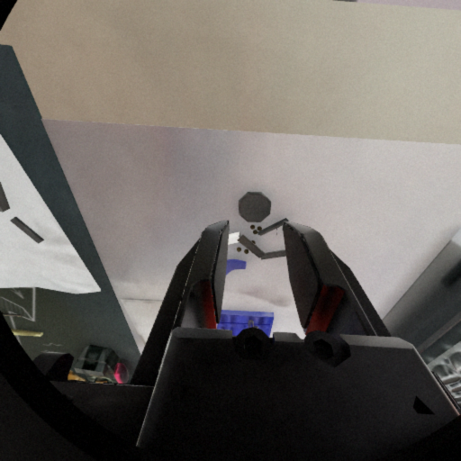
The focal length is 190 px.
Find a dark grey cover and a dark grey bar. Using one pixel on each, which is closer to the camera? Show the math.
Dark grey cover: at (254, 205), depth ≈ 12.3 cm
Dark grey bar: at (28, 229), depth ≈ 14.5 cm
Depths: 12.3 < 14.5
Answer: dark grey cover
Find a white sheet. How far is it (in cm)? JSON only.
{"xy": [58, 275], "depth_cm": 17.5}
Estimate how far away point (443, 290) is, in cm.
13.3
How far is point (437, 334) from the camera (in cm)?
13.9
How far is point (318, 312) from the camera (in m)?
0.062
